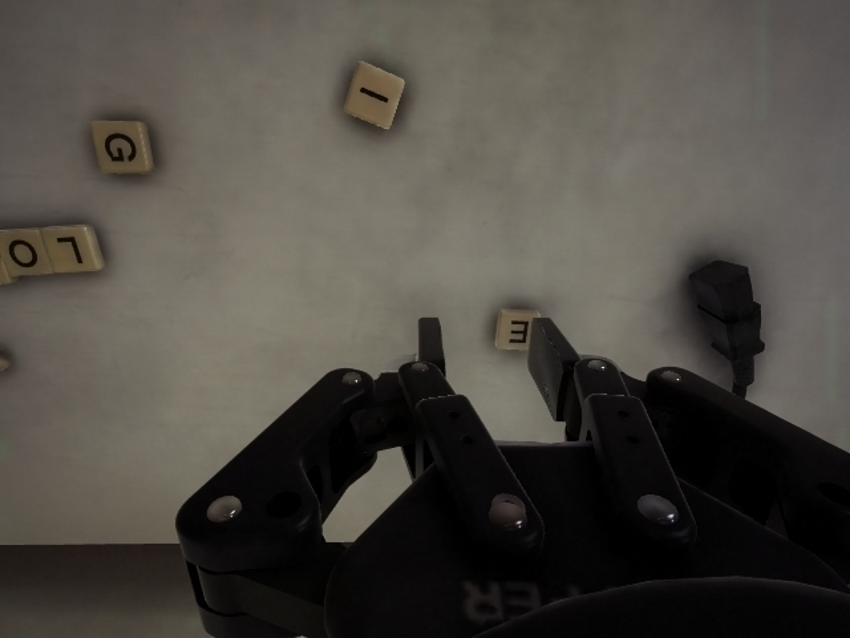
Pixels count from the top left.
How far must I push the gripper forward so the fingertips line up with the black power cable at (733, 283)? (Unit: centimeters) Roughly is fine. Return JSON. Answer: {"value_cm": 2}
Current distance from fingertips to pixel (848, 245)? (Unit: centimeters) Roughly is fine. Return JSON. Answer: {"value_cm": 19}
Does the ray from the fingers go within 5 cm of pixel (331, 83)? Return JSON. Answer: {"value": false}
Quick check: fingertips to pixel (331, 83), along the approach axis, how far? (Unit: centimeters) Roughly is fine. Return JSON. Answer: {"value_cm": 5}
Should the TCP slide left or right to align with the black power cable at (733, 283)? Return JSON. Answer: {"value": "right"}
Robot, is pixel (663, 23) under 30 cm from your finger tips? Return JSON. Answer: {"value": true}
